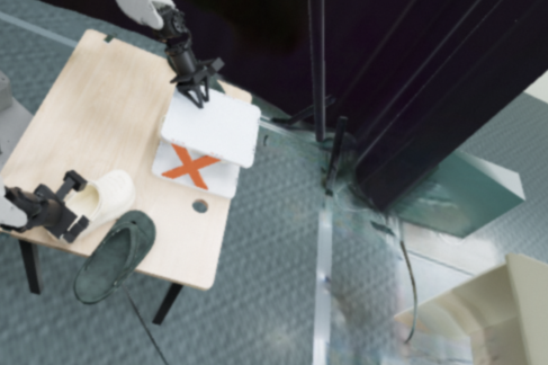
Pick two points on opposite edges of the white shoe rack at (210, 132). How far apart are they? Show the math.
Actual span ≈ 29.5 cm
Edges: (193, 188), (223, 93)
Span in pixels = √((223 − 193)² + (188 − 93)²) = 100 px
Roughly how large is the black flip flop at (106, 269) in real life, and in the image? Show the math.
Actual span ≈ 28.6 cm
Edges: (82, 302), (148, 215)
Span in pixels = √((148 − 82)² + (302 − 215)²) = 109 px
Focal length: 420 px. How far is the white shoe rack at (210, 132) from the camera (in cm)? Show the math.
Depth = focal length × actual span ÷ span in pixels = 420 × 29.5 ÷ 100 = 123.9 cm
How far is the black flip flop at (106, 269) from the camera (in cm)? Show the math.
Depth = focal length × actual span ÷ span in pixels = 420 × 28.6 ÷ 109 = 110.2 cm
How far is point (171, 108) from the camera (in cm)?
114.6
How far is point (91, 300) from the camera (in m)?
0.982
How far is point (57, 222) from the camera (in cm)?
90.9
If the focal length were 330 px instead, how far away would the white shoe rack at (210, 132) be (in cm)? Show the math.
Depth = focal length × actual span ÷ span in pixels = 330 × 29.5 ÷ 100 = 97.3 cm
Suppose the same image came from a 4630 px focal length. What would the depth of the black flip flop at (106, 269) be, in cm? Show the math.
Depth = focal length × actual span ÷ span in pixels = 4630 × 28.6 ÷ 109 = 1214.8 cm
